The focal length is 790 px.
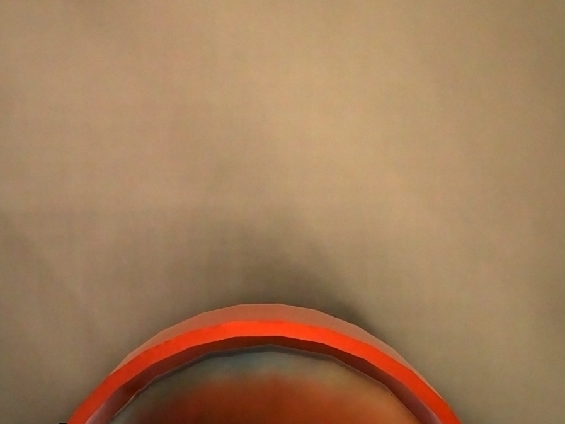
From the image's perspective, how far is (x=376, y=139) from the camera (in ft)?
0.426

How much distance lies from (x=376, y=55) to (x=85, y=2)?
0.048m

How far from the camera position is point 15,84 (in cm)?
12.7

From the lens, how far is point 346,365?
0.096 meters

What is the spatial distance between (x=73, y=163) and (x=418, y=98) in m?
0.058

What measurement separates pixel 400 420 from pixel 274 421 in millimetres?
15

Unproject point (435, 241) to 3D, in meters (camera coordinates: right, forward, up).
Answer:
(0.025, 0.131, -0.005)

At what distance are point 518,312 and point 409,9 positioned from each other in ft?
0.174

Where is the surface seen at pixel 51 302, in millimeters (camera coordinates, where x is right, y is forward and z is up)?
(-38, 129, -15)

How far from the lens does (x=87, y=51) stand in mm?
127

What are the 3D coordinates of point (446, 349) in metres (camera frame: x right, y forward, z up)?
(0.027, 0.132, -0.023)

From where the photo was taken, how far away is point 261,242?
13.0cm

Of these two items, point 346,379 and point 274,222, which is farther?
point 274,222

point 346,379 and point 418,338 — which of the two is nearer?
point 346,379

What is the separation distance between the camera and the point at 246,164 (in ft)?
0.424

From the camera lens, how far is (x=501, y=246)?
0.433ft

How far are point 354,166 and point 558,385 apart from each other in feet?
0.165

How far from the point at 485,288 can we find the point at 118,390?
0.062m

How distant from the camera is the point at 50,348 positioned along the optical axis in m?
0.129

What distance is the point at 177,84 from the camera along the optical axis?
0.128 m
